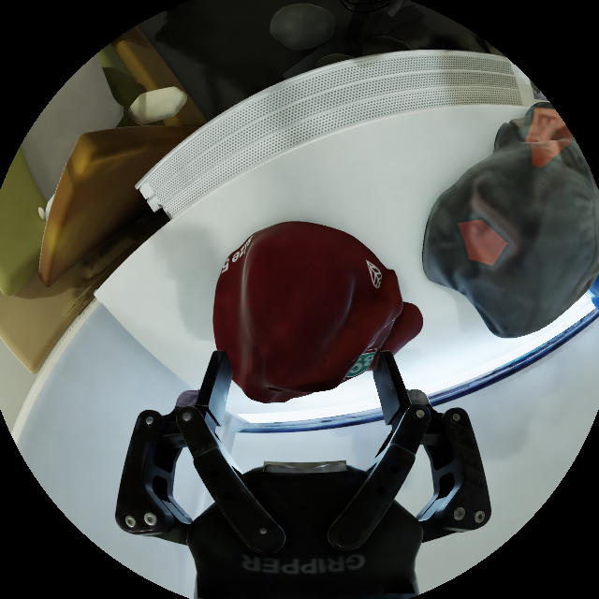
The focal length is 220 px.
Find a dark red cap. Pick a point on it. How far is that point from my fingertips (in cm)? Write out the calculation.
Where the fingertips would meet: at (303, 348), depth ≈ 13.1 cm
Dark red cap: at (326, 315), depth ≈ 14.2 cm
Forward = object depth - fingertip depth = 14.2 - 13.1 = 1.1 cm
Right of the fingertips ≈ 1.5 cm
Down from the fingertips ≈ -1.9 cm
Total distance = √(forward² + right² + down²) = √(1.1² + 1.5² + (-1.9)²) = 2.7 cm
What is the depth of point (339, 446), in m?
0.35
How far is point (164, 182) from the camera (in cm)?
30.0
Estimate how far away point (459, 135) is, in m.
0.11
